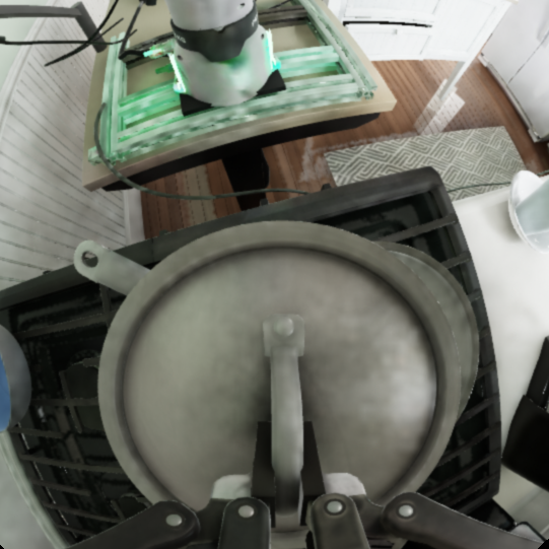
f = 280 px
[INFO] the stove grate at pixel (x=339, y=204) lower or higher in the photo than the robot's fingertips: higher
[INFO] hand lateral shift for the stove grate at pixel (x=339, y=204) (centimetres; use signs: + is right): 7.2
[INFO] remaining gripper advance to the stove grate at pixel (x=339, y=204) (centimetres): 22.1
